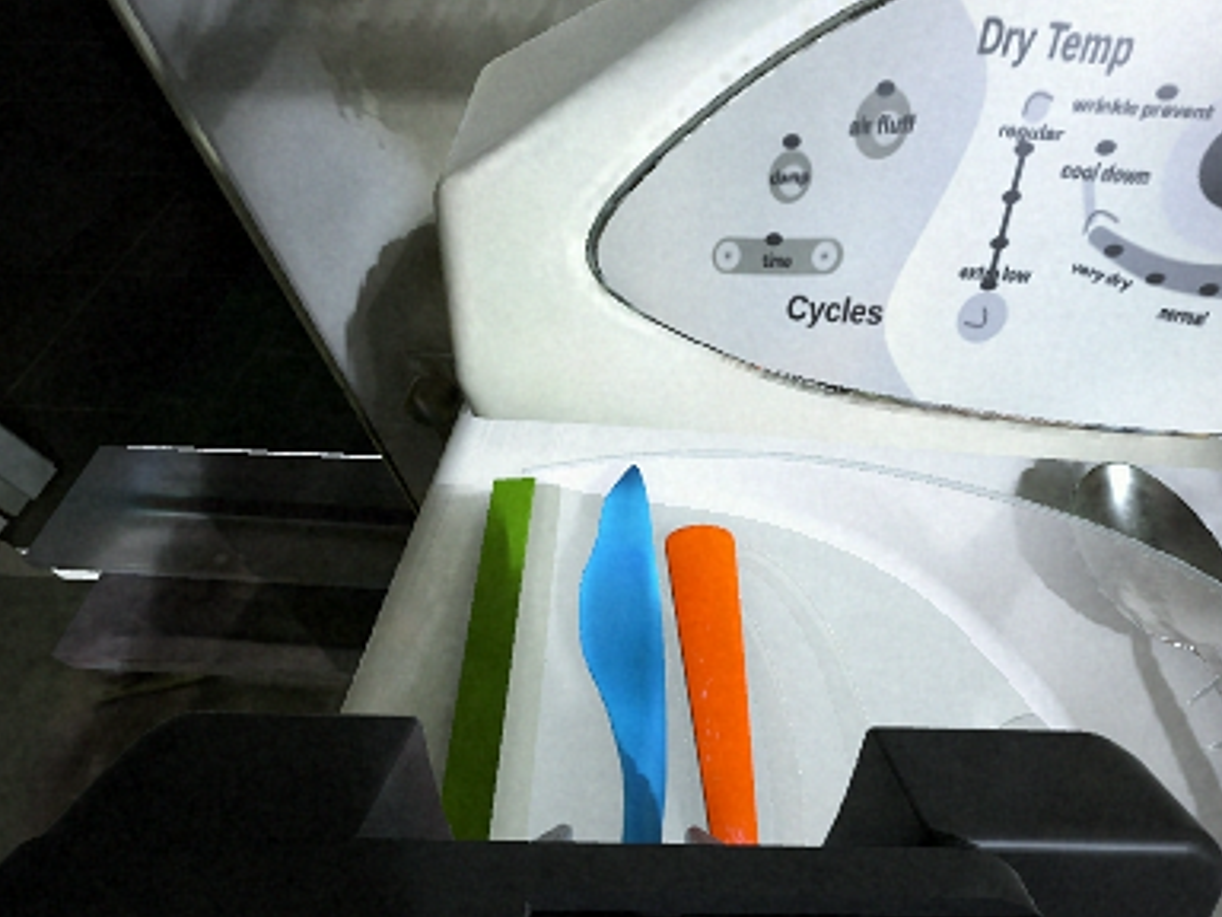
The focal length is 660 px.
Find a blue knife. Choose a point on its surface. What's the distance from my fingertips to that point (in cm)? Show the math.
Where the fingertips would meet: at (628, 842), depth ≈ 14.6 cm
Blue knife: at (618, 574), depth ≈ 20.0 cm
Forward = object depth − fingertip depth = 20.0 − 14.6 = 5.4 cm
Right of the fingertips ≈ -0.4 cm
Down from the fingertips ≈ -5.2 cm
Total distance = √(forward² + right² + down²) = √(5.4² + (-0.4)² + (-5.2)²) = 7.5 cm
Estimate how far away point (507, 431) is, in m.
0.250
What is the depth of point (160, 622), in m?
1.169
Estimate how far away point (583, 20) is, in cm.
21.5
